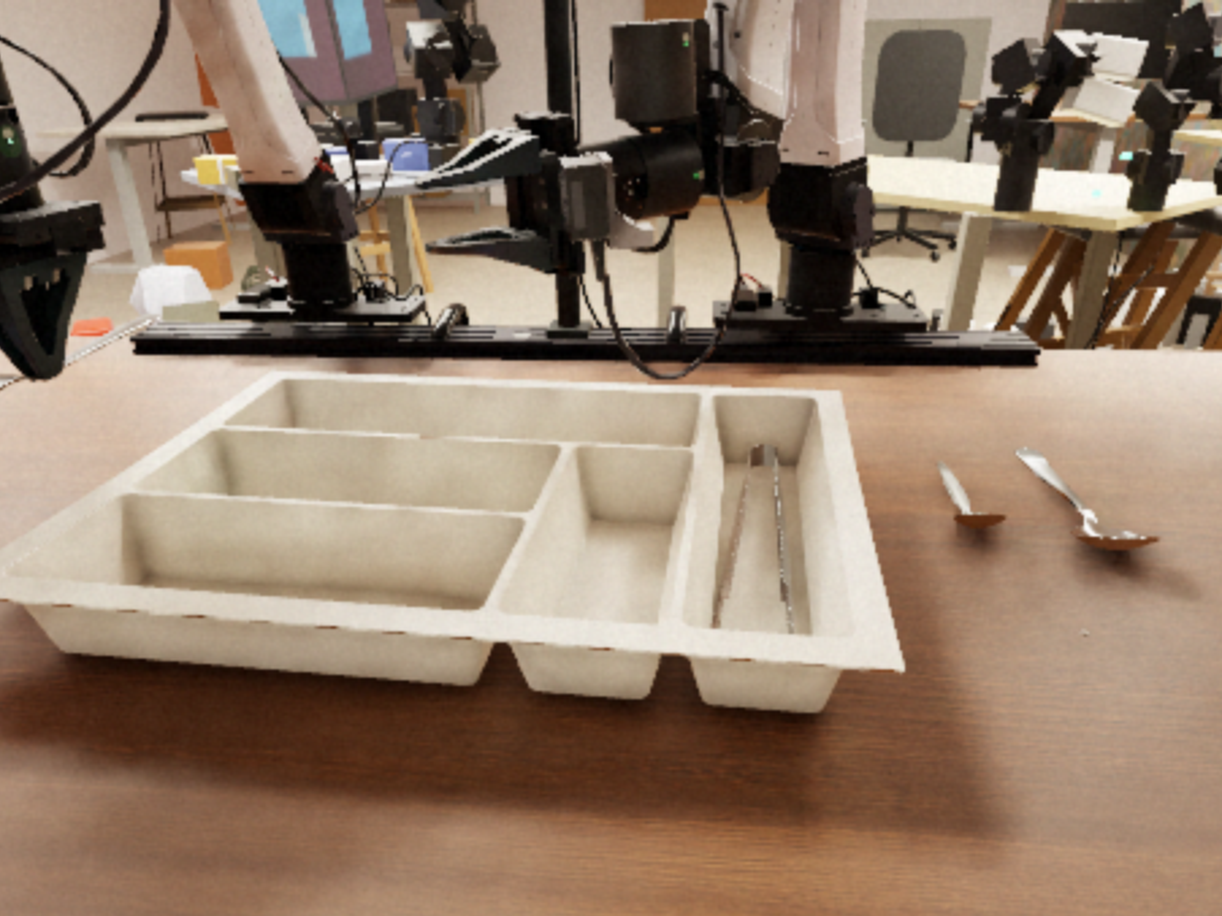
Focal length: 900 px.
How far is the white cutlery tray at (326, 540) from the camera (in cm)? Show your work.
Real size ≈ 43.1 cm
Edges: (54, 515), (874, 554)
Size in the image = √((874 - 54)² + (554 - 515)²) = 821 px
Depth = focal length × real size / size in the image = 900 × 43.1 / 821 = 47.2 cm
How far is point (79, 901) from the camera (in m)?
0.324
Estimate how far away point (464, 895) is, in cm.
32.3
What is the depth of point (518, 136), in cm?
57.4
